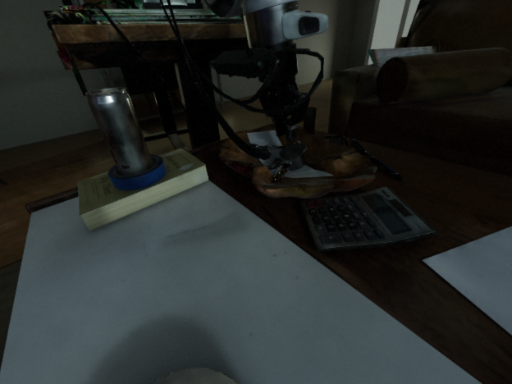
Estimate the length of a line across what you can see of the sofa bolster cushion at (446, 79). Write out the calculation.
True span ≈ 16.8 cm
Endpoints: (443, 52), (448, 96)
Apparent span = √((448 - 443)² + (96 - 52)²) = 44 px
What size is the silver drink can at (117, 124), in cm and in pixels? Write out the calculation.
True span ≈ 14.3 cm
Endpoints: (104, 88), (135, 174)
Apparent span = √((135 - 104)² + (174 - 88)²) = 91 px
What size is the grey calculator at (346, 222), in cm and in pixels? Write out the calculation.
True span ≈ 14.2 cm
Endpoints: (308, 229), (415, 211)
Apparent span = √((415 - 308)² + (229 - 211)²) = 109 px
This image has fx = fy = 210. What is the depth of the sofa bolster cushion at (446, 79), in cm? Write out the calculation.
Distance = focal length × true span / apparent span = 210 × 16.8 / 44 = 80.2 cm
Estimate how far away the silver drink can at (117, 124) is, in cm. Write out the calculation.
Distance = focal length × true span / apparent span = 210 × 14.3 / 91 = 33.0 cm
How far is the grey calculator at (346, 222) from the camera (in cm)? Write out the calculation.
Distance = focal length × true span / apparent span = 210 × 14.2 / 109 = 27.4 cm
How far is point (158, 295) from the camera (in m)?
0.232
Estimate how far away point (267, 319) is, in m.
0.203
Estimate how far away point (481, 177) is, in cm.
37.8
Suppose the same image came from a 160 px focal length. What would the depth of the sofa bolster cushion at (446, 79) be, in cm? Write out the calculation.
Distance = focal length × true span / apparent span = 160 × 16.8 / 44 = 61.1 cm
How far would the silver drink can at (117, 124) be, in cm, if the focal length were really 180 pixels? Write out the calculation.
Distance = focal length × true span / apparent span = 180 × 14.3 / 91 = 28.3 cm
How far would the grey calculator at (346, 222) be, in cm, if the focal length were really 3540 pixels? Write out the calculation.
Distance = focal length × true span / apparent span = 3540 × 14.2 / 109 = 461.2 cm
